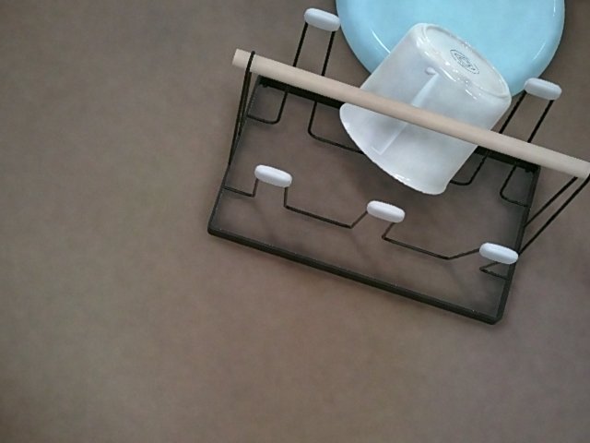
**Tell me how far into the scene the black wire rack at (274, 200) sits, measured from the camera.
(1) 217 mm
(2) 2174 mm
(3) 468 mm
(4) 1008 mm**
(4)

**Give the 3D distance separating pixel (114, 20) and the black wire rack at (274, 200).
(1) 187 mm
(2) 113 mm**
(1)

**how far away is pixel (558, 104) from the camera in this shot
(1) 626 mm
(2) 1784 mm
(3) 1057 mm
(4) 3013 mm**
(3)

**Calculate the distance from pixel (163, 8) to pixel (189, 213).
(1) 295 mm
(2) 166 mm**
(2)

